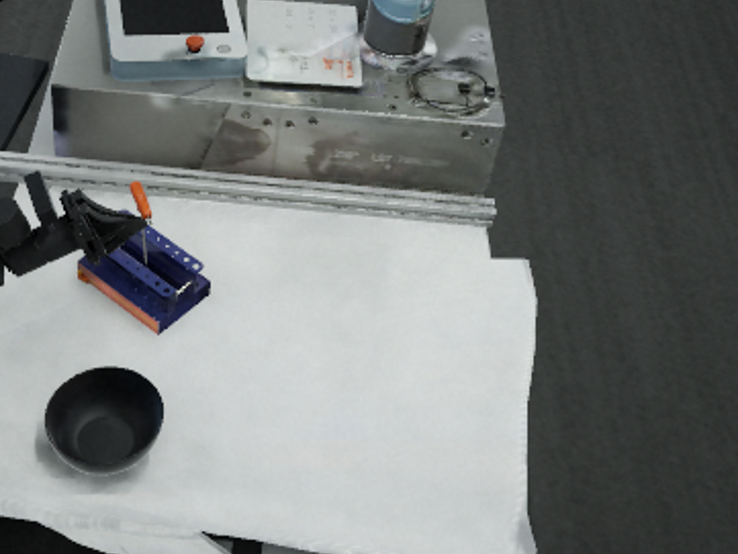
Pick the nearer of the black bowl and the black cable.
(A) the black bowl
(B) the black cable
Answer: (A) the black bowl
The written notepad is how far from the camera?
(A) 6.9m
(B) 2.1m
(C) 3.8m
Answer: (B) 2.1m
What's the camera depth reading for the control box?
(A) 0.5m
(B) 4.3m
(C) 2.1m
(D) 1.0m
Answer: (C) 2.1m
